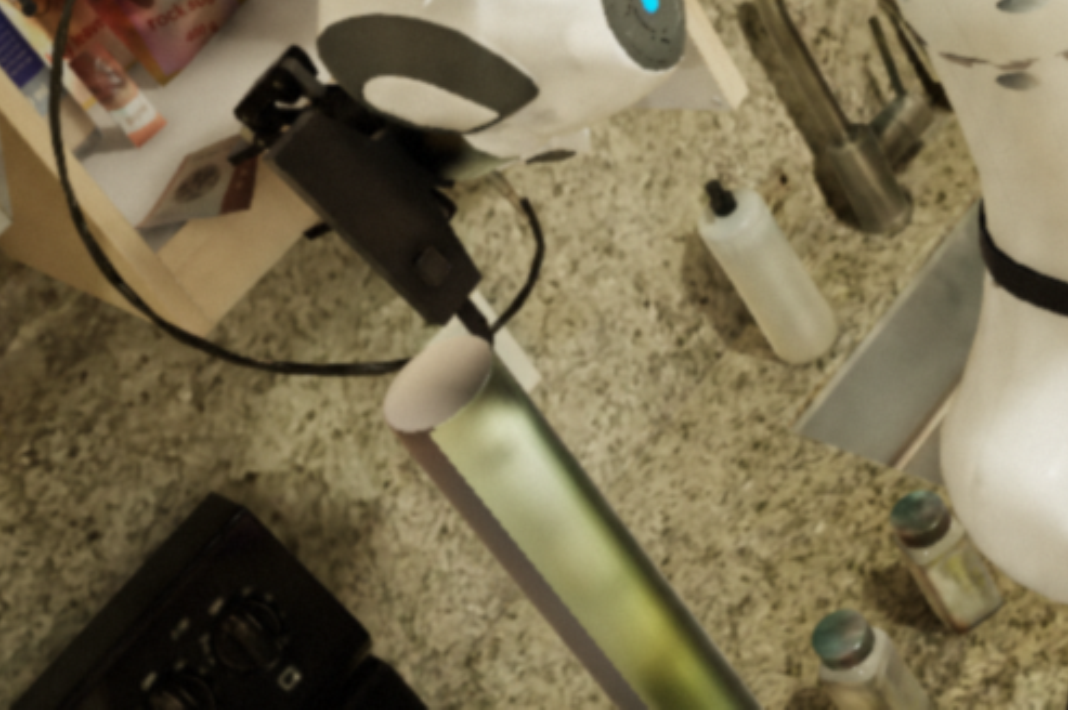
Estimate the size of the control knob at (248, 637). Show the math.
True span ≈ 5.0 cm
Endpoints: (248, 601), (248, 668)
Apparent span = 668 − 601 = 67 px
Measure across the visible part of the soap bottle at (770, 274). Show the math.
True span ≈ 6.1 cm
Endpoints: (739, 294), (797, 257)
Apparent span = √((797 − 739)² + (294 − 257)²) = 69 px
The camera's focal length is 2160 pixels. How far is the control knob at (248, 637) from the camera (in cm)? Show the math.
Depth = focal length × true span ÷ apparent span = 2160 × 5.0 ÷ 67 = 161.2 cm
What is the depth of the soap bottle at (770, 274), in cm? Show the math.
Depth = focal length × true span ÷ apparent span = 2160 × 6.1 ÷ 69 = 191.0 cm
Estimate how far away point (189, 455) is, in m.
1.71
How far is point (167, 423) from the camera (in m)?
1.69
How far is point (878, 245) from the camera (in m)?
2.06
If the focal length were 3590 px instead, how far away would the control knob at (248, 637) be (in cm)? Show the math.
Depth = focal length × true span ÷ apparent span = 3590 × 5.0 ÷ 67 = 267.9 cm
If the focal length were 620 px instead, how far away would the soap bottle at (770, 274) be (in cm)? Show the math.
Depth = focal length × true span ÷ apparent span = 620 × 6.1 ÷ 69 = 54.8 cm
